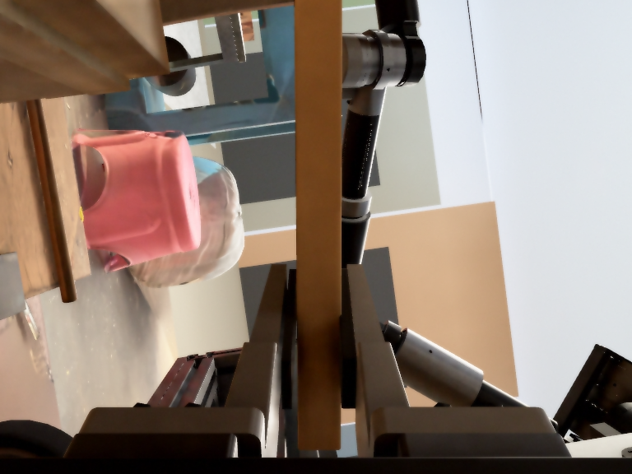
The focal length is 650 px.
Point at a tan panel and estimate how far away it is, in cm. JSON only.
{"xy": [322, 275], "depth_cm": 14.8}
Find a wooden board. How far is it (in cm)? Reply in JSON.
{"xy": [29, 32], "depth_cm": 9.6}
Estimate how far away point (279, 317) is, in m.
0.148
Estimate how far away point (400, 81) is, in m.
0.644
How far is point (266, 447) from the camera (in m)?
0.103
